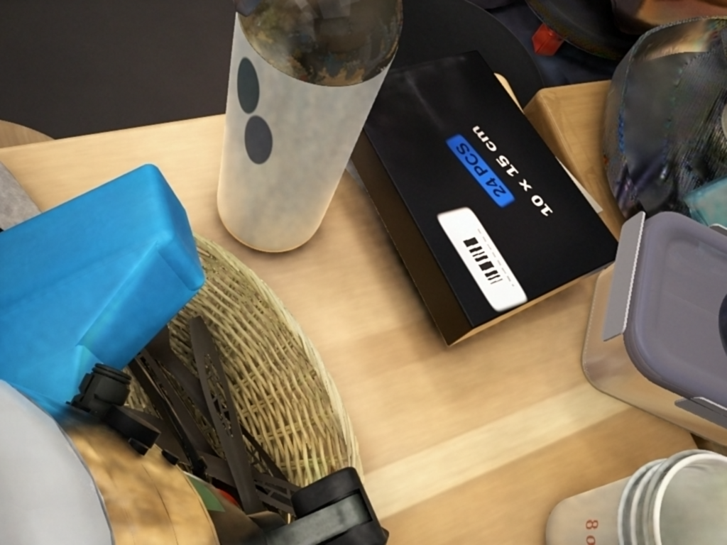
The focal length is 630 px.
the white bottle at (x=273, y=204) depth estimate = 14 inches
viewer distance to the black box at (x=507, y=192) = 16 inches
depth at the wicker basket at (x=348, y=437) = 13 inches
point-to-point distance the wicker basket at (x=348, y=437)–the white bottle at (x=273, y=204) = 5 inches
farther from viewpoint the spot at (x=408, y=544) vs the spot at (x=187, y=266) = the spot at (x=408, y=544)
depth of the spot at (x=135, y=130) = 16 inches
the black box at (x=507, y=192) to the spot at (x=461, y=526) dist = 8 inches
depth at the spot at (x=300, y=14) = 9 inches
